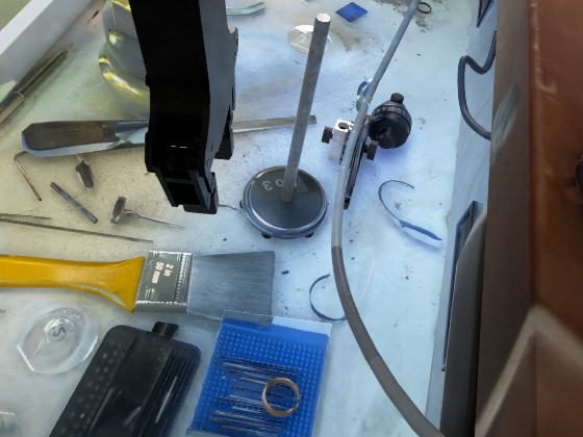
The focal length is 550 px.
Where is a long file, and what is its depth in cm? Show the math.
Location: (39, 143)
Edge pixels: (84, 119), (86, 152)
Apparent span = √((86 - 84)² + (152 - 119)²) = 33 px
Real span ≈ 2.8 cm
Depth = focal length × real span / apparent span = 550 × 2.8 / 33 = 46.7 cm
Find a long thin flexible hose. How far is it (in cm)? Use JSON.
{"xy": [420, 425], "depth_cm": 15.8}
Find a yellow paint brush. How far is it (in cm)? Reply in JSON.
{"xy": [173, 278], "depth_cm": 39.8}
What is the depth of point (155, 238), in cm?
43.0
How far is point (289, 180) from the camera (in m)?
0.44
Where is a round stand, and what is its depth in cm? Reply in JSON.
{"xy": [299, 214], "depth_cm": 45.5}
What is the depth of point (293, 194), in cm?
46.6
